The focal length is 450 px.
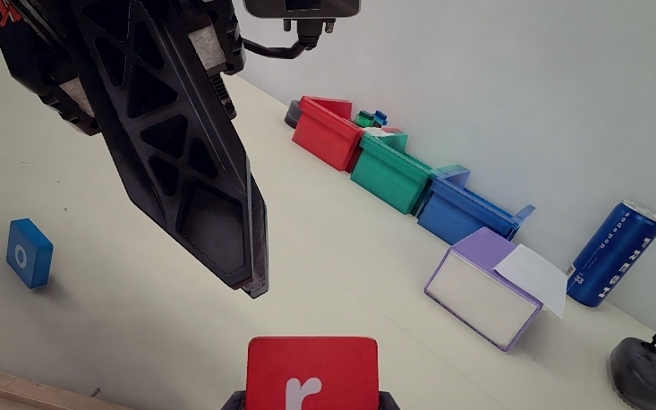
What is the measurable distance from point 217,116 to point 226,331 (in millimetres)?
232

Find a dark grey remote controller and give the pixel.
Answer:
[645, 382]

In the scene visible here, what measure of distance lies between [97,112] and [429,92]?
2.333 ft

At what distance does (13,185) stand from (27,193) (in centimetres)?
1.4

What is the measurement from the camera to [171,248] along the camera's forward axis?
365 millimetres

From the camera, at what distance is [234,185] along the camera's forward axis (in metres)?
0.103

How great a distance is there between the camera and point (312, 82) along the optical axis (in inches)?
34.67

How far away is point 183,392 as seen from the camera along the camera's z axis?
255 millimetres

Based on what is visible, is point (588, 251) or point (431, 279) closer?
point (431, 279)

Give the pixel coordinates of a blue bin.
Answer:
[450,209]

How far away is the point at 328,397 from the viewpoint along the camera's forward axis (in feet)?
0.352

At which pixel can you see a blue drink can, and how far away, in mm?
(634, 225), 557 mm

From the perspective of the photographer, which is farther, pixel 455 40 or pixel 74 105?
pixel 455 40

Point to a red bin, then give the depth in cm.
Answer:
(339, 138), 67.9 cm

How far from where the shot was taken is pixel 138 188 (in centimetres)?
10.3

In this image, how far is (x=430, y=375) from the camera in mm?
353

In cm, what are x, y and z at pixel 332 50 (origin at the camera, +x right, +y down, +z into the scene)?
(0.9, -29.1, 84.7)

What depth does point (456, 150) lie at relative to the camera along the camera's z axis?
0.751m

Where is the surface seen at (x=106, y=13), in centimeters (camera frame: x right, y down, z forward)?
(-5.5, -4.8, 11.2)

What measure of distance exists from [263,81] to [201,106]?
0.874m

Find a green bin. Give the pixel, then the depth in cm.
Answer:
(391, 170), 63.9 cm

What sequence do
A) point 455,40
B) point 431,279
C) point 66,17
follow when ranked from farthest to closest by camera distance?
point 455,40, point 431,279, point 66,17

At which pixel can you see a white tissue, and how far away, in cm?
(517,269), 45.2 cm
